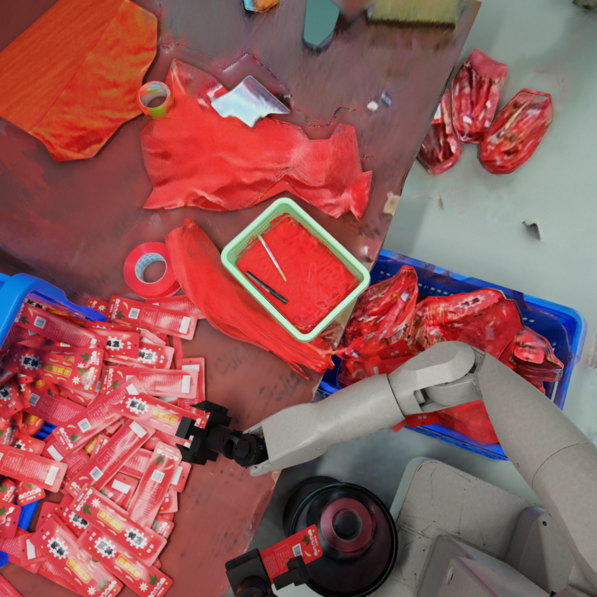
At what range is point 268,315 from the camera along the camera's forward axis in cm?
134.3

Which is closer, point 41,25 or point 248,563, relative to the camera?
point 248,563

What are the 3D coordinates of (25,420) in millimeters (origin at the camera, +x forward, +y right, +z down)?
(1316, -666, 299)

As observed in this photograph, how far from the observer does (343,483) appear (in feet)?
4.180

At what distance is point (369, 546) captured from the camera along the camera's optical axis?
1480mm

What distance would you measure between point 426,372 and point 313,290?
1.371ft

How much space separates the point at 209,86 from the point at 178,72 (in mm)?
107

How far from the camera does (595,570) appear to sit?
2.170 feet

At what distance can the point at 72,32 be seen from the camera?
5.274 ft

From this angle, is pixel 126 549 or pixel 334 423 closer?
pixel 334 423

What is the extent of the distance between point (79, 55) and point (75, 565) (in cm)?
137.3

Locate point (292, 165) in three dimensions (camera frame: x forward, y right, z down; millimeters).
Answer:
(1448, -16, -357)

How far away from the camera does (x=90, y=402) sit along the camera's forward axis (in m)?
1.313

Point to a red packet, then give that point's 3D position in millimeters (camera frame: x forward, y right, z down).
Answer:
[141,544], at (1230, -359, 563)

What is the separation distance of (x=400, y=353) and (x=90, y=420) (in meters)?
0.752

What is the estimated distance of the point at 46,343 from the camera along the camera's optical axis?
51.65 inches

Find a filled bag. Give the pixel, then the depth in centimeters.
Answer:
(467, 322), 135.1 centimeters

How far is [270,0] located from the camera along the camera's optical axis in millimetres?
1616

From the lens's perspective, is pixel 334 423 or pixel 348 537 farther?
pixel 348 537
